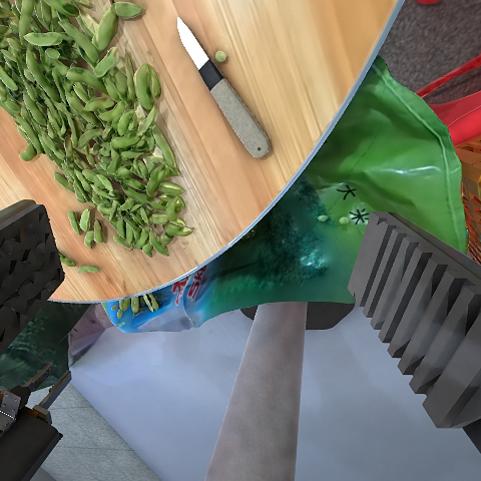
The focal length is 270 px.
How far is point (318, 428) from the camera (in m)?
1.600
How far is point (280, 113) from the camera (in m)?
0.273
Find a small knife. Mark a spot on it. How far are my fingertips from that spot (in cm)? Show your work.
Where the fingertips would meet: pixel (213, 248), depth ≈ 7.3 cm
Small knife: pixel (242, 125), depth ≈ 27.7 cm
Forward = object depth - fingertip depth = 27.7 - 7.3 = 20.4 cm
Right of the fingertips ≈ 1.9 cm
Down from the fingertips ≈ -11.8 cm
Distance = √(forward² + right² + down²) = √(20.4² + 1.9² + (-11.8)²) = 23.6 cm
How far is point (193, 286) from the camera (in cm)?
54.2
